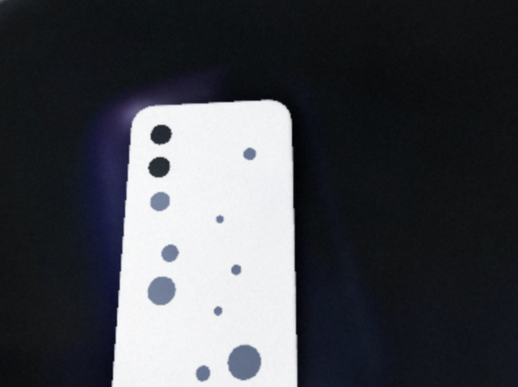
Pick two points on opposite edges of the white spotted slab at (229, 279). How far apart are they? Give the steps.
True size ~ 8.0 cm
Endpoints: (120, 282), (294, 278)
Size in pixels = sqrt((294 - 120)**2 + (282 - 278)**2) = 174 px
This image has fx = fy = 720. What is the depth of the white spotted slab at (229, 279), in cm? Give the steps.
Depth = focal length * true size / size in pixels = 720 * 8.0 / 174 = 33.1 cm
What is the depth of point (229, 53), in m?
0.386
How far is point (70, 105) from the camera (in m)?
0.377
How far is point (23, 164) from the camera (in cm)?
36.5
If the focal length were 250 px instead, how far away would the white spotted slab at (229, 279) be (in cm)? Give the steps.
Depth = focal length * true size / size in pixels = 250 * 8.0 / 174 = 11.5 cm
